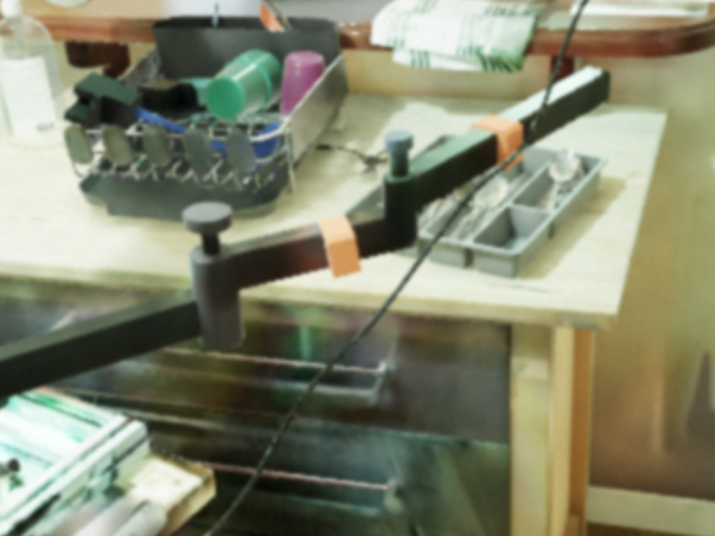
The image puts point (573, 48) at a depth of 177 cm.
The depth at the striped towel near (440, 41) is 181 cm.
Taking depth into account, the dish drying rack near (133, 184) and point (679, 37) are 82 cm apart.
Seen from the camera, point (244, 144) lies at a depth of 156 cm.
